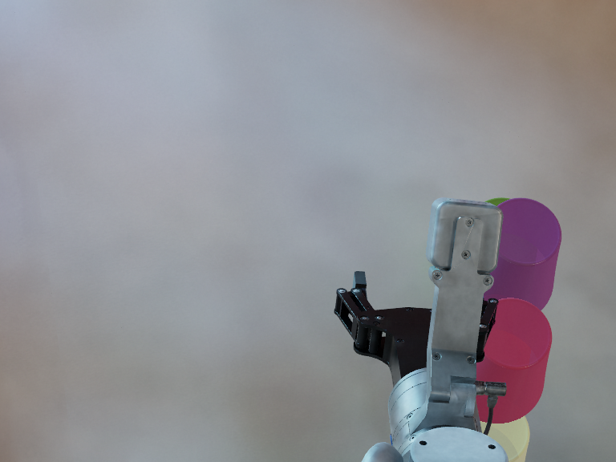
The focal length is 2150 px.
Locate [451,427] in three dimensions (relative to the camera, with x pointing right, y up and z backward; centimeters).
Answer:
(8.6, -11.7, -128.9)

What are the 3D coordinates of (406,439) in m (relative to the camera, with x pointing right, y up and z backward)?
(0.060, -0.128, -1.325)

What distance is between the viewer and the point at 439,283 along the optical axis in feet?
4.336

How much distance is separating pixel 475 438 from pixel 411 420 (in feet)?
0.209

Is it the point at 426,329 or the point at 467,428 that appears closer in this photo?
the point at 467,428

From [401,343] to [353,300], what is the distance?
2.96 inches

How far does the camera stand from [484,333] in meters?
1.453

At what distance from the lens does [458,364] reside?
1.322 m

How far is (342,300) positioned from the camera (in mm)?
1479

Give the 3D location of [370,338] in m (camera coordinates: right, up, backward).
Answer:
(0.042, -0.073, -1.465)

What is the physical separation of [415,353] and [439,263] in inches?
4.46

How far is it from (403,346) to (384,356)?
28 millimetres

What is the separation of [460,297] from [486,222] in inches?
1.93

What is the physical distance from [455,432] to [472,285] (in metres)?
0.096

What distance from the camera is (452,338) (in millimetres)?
1326

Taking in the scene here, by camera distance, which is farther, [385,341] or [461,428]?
[385,341]

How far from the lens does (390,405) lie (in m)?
1.378

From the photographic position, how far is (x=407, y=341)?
4.695 ft

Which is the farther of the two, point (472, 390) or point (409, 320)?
point (409, 320)

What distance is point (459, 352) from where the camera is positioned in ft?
4.352

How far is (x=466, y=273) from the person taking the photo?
4.338 ft
